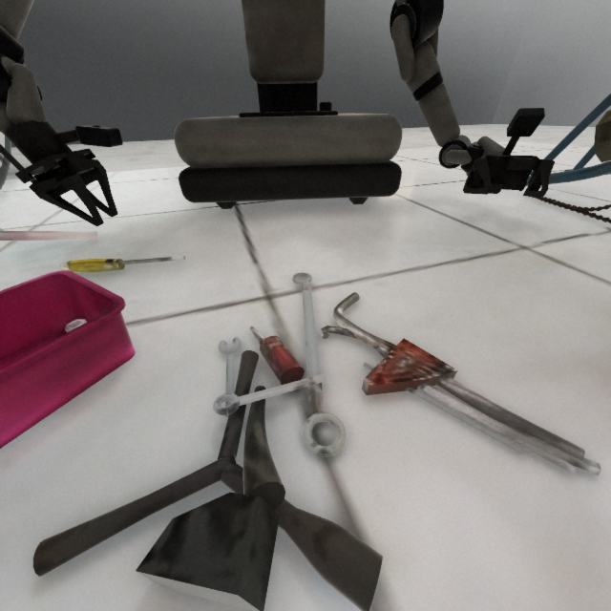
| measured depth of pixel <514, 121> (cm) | 48 |
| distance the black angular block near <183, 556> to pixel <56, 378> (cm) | 17 |
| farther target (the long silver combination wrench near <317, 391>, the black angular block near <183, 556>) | long silver combination wrench |
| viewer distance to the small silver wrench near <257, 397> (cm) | 20 |
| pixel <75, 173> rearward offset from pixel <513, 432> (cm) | 21 |
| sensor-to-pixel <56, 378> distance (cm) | 20 |
